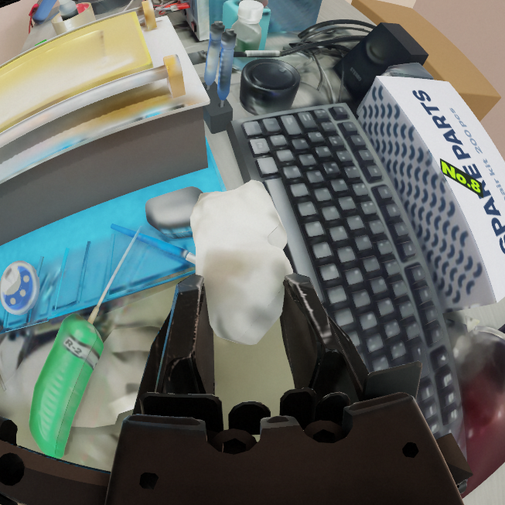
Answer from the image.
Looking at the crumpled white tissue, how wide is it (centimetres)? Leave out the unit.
3.1
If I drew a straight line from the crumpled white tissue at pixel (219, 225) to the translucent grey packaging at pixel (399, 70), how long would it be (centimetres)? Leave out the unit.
28.9
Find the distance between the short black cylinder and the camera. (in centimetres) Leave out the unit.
26.5
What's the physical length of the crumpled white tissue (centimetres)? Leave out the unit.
5.4
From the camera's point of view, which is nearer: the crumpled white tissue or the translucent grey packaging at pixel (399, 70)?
crumpled white tissue
